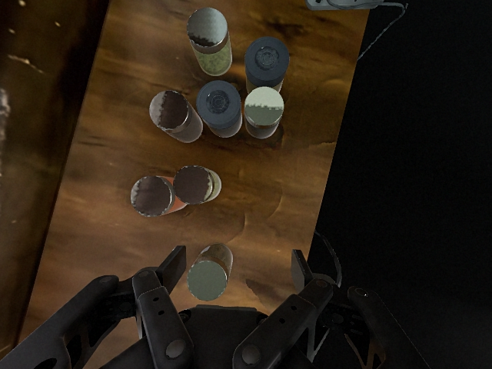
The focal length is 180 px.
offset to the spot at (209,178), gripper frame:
left by 66 millimetres; up by 48 millimetres; forward by 156 millimetres
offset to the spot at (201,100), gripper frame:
left by 85 millimetres; up by 186 millimetres; forward by 183 millimetres
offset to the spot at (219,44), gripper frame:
left by 54 millimetres; up by 290 millimetres; forward by 207 millimetres
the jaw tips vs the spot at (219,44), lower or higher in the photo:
lower
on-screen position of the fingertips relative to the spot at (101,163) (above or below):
below
